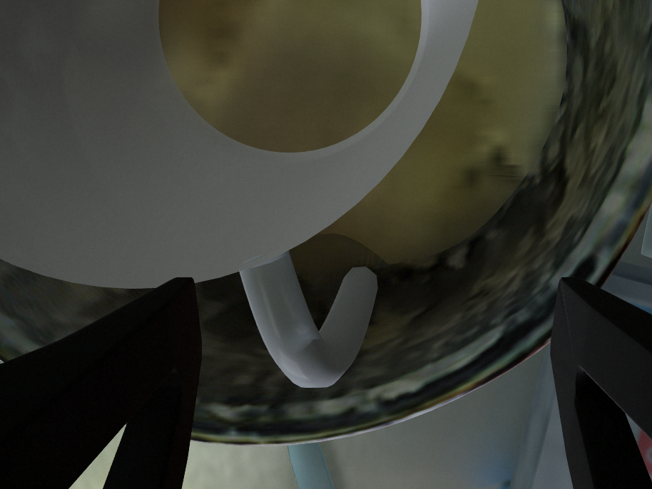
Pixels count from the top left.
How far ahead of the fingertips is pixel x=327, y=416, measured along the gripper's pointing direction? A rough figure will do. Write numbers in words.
seven centimetres

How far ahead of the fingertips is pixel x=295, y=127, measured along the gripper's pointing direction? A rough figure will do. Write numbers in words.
twenty-one centimetres

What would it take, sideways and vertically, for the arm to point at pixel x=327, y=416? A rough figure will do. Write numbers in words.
one centimetre to the left and nine centimetres down

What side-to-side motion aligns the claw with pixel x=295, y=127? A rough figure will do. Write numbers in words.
three centimetres to the left

